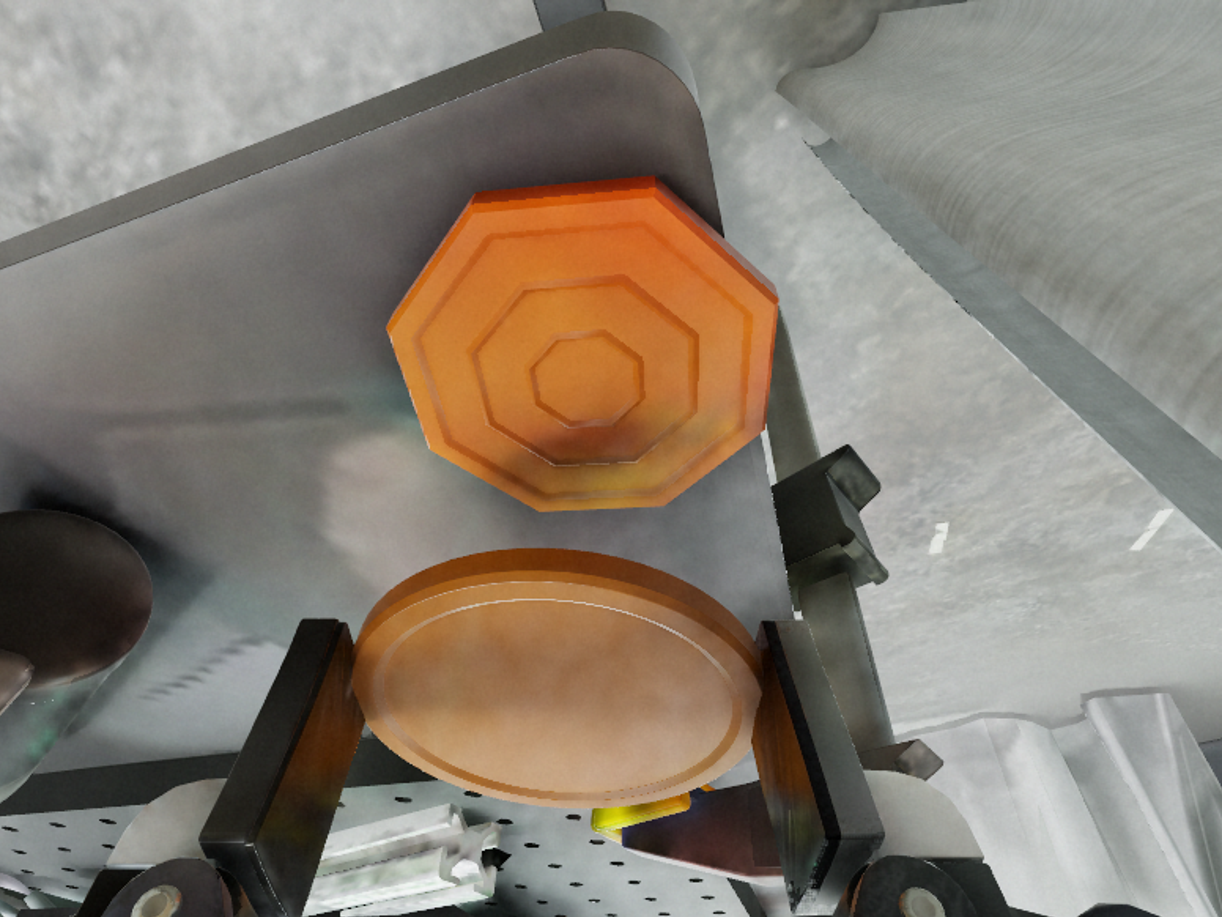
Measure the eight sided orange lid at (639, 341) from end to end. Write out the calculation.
Actual size ≈ 6.2 cm
Edge pixels: (400, 364), (776, 329)
Size in pixels = sqrt((776 - 400)^2 + (364 - 329)^2) = 378 px
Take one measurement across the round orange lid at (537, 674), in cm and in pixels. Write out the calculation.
Actual size ≈ 6.3 cm
Edge pixels: (353, 648), (758, 706)
Size in pixels = sqrt((758 - 353)^2 + (706 - 648)^2) = 409 px
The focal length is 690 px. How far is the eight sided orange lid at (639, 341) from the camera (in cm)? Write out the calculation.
Distance from the camera = focal length * actual size / size in pixels = 690 * 6.2 / 378 = 11.3 cm
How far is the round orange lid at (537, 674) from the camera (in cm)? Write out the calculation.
Distance from the camera = focal length * actual size / size in pixels = 690 * 6.3 / 409 = 10.6 cm
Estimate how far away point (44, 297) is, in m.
0.117
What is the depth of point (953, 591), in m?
1.526
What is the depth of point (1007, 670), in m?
1.753
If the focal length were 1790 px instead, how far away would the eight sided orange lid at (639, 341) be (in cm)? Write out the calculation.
Distance from the camera = focal length * actual size / size in pixels = 1790 * 6.2 / 378 = 29.4 cm
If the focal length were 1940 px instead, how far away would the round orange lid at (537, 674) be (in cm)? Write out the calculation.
Distance from the camera = focal length * actual size / size in pixels = 1940 * 6.3 / 409 = 29.9 cm
